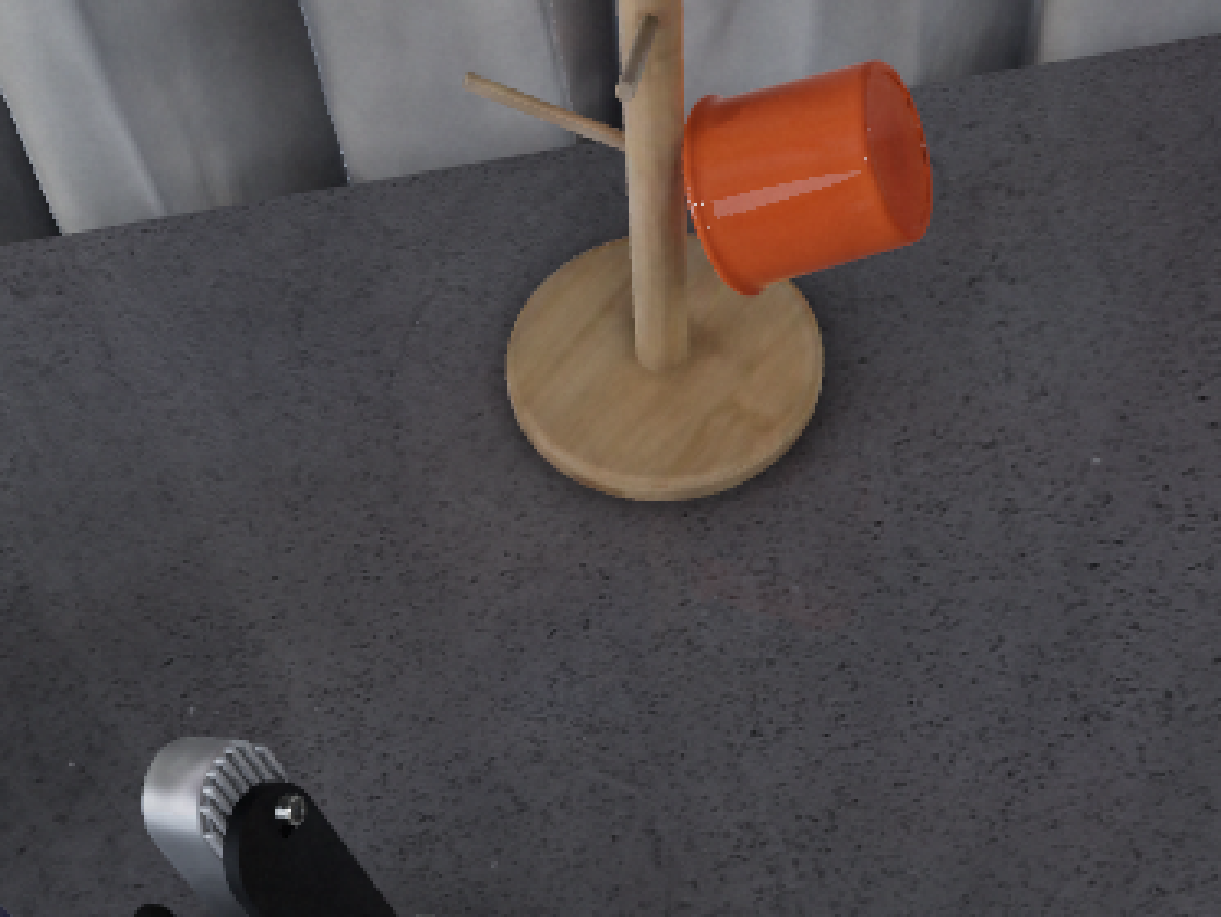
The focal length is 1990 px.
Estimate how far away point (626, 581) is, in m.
0.789
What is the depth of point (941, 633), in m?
0.763
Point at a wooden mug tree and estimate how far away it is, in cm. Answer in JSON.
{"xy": [590, 391], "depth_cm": 81.9}
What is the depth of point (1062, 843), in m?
0.717
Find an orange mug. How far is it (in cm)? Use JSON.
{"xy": [803, 152], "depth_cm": 67.9}
